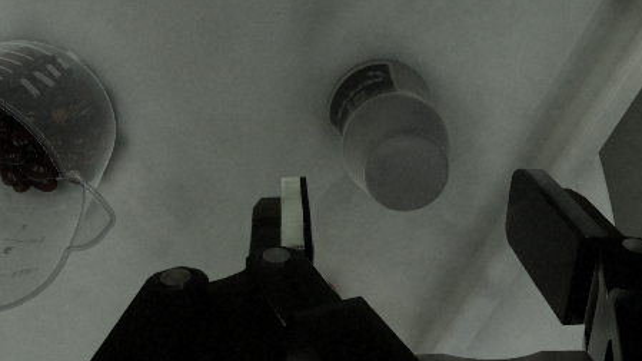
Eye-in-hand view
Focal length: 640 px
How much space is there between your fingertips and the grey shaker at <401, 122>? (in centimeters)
Approximately 4.9 cm.
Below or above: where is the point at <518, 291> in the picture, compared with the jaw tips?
Below.
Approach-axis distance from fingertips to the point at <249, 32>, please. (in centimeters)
Approximately 10.8 cm.
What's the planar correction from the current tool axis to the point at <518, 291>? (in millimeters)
Right by 84 mm; down by 105 mm.
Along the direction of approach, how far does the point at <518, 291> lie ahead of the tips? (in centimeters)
Approximately 11.1 cm.
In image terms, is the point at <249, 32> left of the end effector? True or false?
True.
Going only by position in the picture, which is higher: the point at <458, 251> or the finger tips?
The finger tips.
